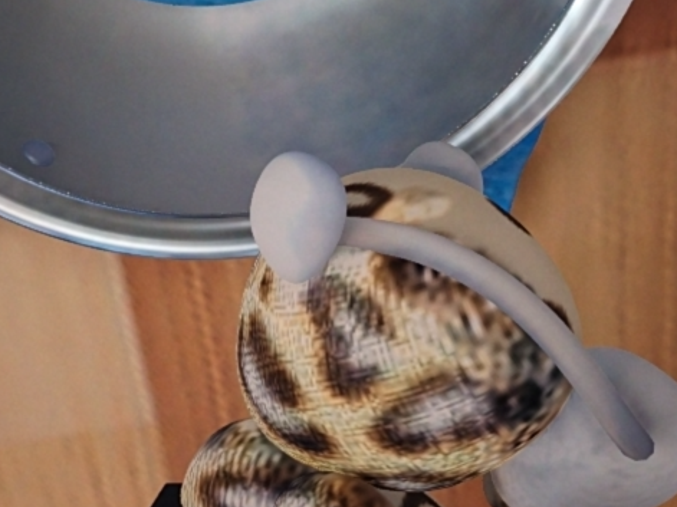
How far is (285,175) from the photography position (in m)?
0.092

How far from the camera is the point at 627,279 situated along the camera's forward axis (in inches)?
7.92

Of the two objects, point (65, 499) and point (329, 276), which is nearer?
point (329, 276)

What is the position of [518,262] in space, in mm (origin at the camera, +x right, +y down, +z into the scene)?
(14, 1, 102)

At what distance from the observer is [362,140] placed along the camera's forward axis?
159 mm

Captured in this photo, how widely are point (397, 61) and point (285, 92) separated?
1.5 cm

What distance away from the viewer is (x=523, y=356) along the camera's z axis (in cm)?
9.8

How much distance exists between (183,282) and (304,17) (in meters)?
0.050

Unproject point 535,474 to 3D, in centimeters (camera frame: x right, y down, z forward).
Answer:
(1.6, 1.8, 10.5)

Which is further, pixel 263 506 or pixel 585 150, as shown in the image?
pixel 585 150

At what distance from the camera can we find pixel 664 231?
7.79 inches

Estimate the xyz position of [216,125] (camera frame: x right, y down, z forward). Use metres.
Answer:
(-0.016, -0.016, 0.164)

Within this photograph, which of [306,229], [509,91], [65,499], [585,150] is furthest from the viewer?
[65,499]

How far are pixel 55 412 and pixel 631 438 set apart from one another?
126 mm

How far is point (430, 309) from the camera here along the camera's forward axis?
9.7 centimetres

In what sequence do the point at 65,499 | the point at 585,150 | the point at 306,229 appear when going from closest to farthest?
the point at 306,229 → the point at 585,150 → the point at 65,499

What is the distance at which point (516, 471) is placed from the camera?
4.21 inches

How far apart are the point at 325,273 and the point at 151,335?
106 mm

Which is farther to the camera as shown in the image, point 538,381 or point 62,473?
point 62,473

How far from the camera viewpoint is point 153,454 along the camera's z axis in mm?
210

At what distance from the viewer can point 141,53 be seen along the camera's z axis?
0.166 m

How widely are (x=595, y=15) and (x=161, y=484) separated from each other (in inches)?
4.38
